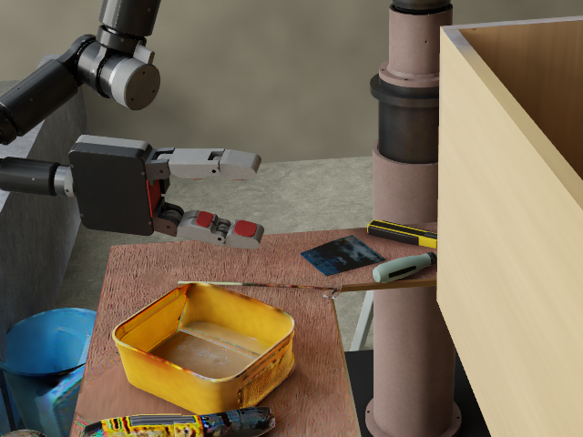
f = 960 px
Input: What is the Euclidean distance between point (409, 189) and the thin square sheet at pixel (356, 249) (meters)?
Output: 0.19
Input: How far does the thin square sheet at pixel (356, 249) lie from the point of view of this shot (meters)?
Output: 1.47
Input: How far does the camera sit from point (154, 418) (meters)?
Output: 1.06
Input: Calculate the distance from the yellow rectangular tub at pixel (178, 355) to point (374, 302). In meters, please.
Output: 0.63
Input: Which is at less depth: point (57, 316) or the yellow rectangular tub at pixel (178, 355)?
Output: yellow rectangular tub at pixel (178, 355)
